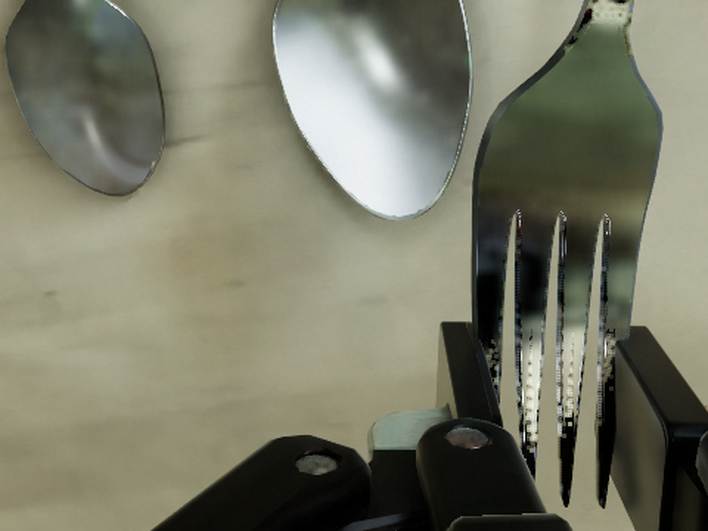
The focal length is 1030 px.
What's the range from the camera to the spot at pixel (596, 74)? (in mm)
145mm

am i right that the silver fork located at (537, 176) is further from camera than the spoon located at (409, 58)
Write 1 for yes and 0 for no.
0

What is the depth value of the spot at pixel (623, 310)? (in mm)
159mm

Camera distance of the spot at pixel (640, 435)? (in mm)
145mm

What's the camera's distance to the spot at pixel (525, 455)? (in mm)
157mm

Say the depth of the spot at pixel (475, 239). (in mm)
157mm

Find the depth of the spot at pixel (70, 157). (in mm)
239mm

